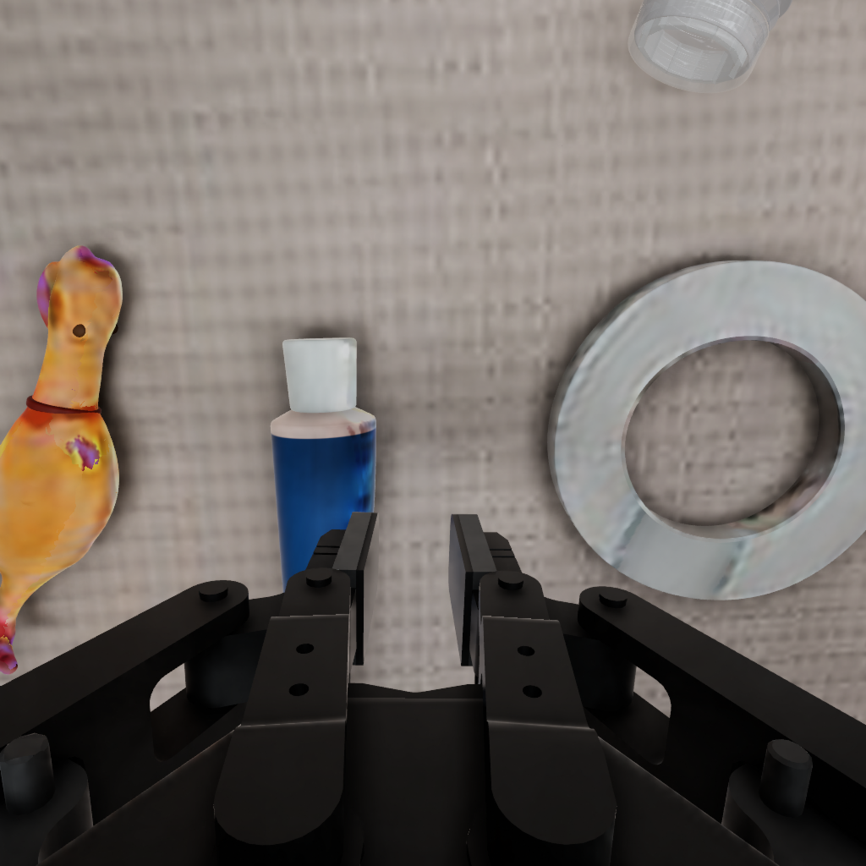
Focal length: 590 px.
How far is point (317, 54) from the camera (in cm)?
19.5
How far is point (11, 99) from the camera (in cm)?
19.5
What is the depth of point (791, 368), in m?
0.22
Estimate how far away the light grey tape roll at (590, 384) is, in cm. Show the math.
Actual size ≈ 12.7 cm
Edge pixels: (706, 263), (706, 599)
Size in pixels = 599 − 263 = 336 px
Depth = focal length × actual size / size in pixels = 590 × 12.7 / 336 = 22.3 cm
